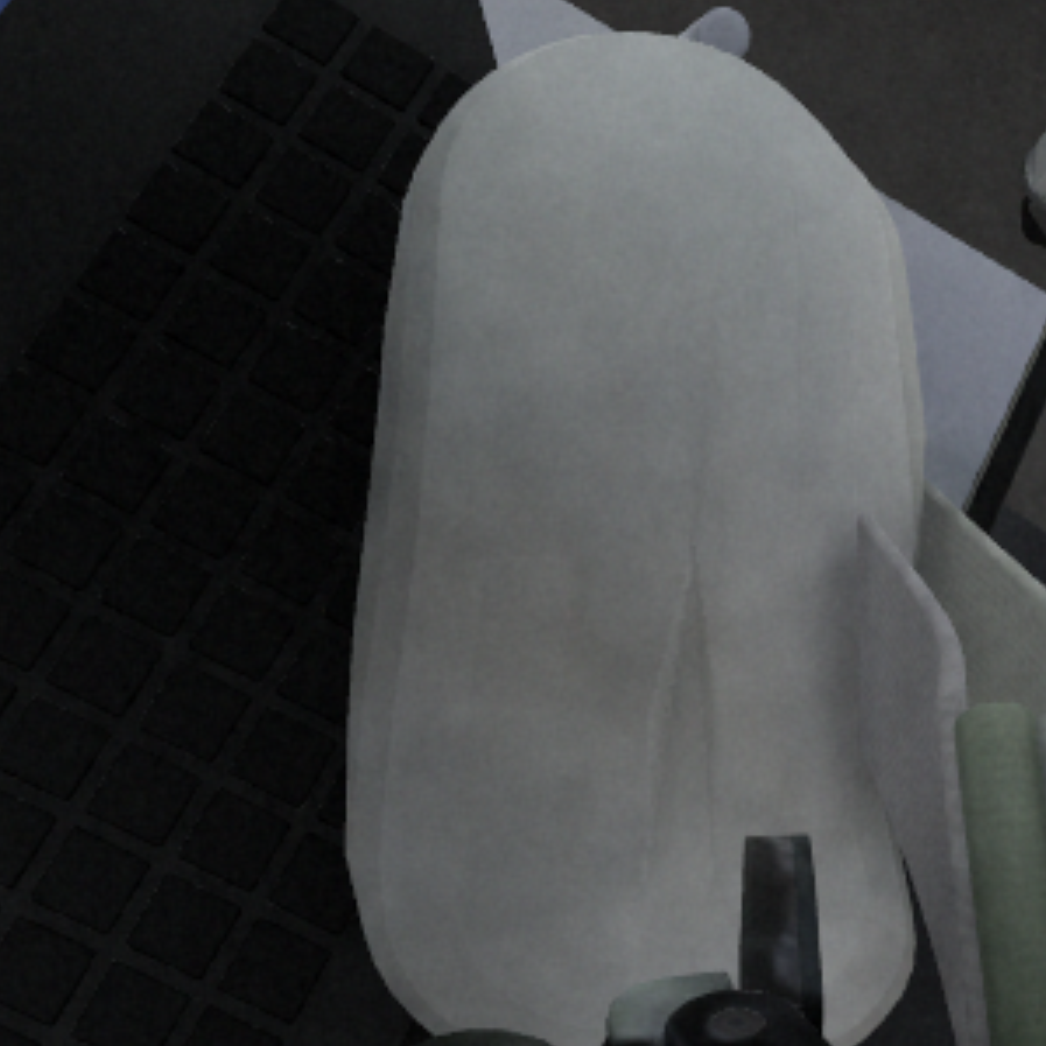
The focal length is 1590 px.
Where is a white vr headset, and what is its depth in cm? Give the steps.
Position in the image: (638, 680)
Edges: (350, 682), (1035, 580)
Size in pixels = √((1035 − 350)² + (682 − 580)²) = 693 px
True size ≈ 10.7 cm
Distance = focal length × true size ÷ size in pixels = 1590 × 10.7 ÷ 693 = 24.5 cm
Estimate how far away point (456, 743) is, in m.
0.246
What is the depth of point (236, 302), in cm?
33.3
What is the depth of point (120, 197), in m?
0.332
